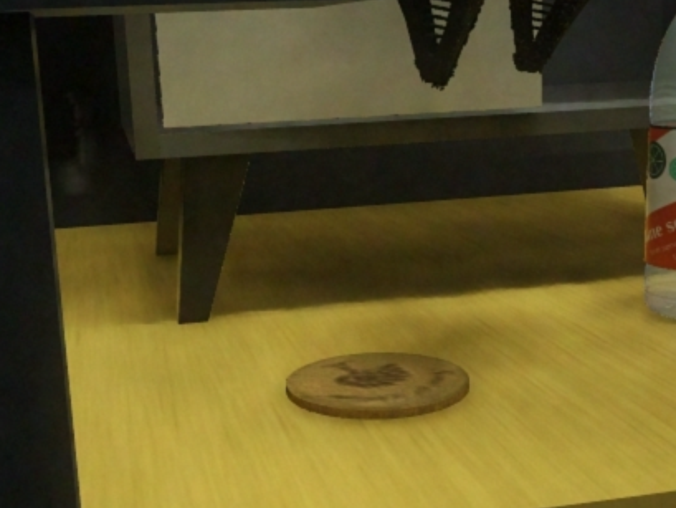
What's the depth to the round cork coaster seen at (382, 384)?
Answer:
approx. 59.3cm
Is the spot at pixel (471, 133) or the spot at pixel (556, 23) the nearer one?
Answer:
the spot at pixel (556, 23)
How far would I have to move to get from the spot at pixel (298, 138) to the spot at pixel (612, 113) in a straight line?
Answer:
approx. 22.9cm
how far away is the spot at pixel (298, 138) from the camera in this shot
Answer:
approx. 73.7cm
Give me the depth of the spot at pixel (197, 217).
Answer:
approx. 75.6cm
